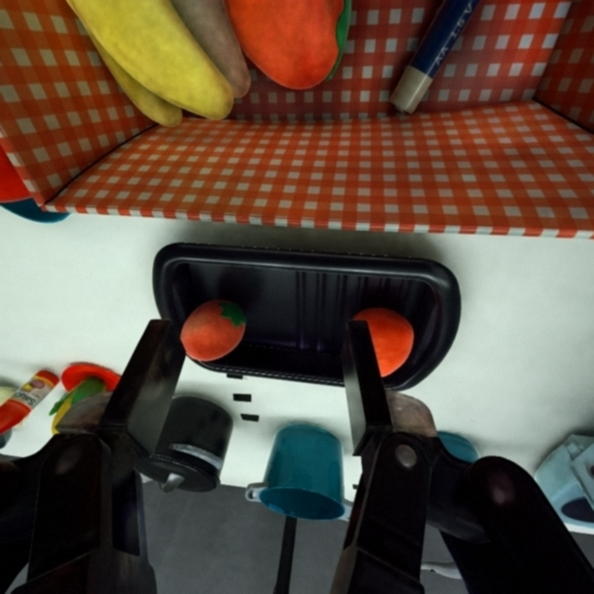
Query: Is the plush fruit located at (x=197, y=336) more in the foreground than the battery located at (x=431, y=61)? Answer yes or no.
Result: no
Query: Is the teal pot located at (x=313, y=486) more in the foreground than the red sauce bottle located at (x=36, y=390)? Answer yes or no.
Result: yes
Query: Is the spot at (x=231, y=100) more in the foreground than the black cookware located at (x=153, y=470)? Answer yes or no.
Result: yes
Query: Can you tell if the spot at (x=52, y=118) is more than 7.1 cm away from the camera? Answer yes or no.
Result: yes
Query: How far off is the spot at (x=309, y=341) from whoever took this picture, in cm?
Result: 29.6 cm
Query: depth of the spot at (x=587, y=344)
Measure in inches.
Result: 9.8 in
